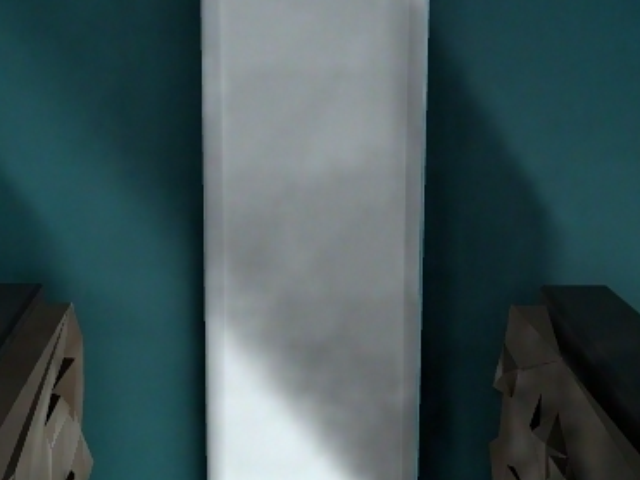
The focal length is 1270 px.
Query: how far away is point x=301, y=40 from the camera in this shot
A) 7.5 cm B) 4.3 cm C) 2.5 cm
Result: A
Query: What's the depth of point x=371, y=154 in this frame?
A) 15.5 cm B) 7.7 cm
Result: B
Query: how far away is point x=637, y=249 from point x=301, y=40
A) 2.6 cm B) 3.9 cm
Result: A
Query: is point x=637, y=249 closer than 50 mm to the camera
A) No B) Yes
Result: A
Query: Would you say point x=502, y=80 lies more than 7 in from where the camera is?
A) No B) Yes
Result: A
